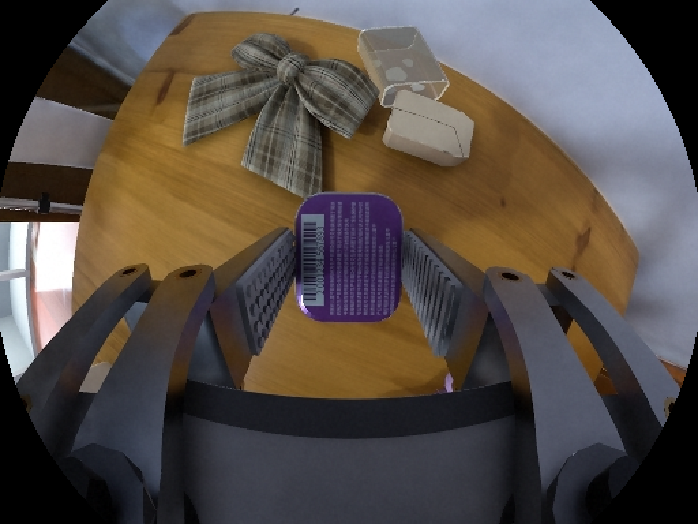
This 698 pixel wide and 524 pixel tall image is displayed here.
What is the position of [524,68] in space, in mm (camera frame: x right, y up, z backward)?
(129, 142, -107)

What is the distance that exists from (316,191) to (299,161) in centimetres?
2.3

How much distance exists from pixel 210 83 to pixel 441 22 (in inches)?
7.31

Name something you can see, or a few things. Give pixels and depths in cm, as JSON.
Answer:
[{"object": "beige block", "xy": [423, 137], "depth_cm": 13.1}, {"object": "purple tin", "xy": [330, 228], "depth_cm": 9.8}, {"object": "plaid fabric bow", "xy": [333, 90], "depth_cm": 12.2}]

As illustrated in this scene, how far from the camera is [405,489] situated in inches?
0.53

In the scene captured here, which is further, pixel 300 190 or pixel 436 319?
pixel 300 190

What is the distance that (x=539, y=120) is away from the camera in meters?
0.146

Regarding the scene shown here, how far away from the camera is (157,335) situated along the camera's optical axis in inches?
0.93

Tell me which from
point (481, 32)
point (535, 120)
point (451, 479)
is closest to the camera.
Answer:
point (451, 479)

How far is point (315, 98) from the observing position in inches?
4.88

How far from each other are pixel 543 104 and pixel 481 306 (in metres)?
0.210

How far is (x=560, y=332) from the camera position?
0.079 feet

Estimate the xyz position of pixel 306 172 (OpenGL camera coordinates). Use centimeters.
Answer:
(-2.7, 5.6, -14.5)

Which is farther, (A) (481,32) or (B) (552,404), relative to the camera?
(A) (481,32)

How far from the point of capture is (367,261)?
0.100 metres

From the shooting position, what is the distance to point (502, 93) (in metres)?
0.146

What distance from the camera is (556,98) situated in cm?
11.0
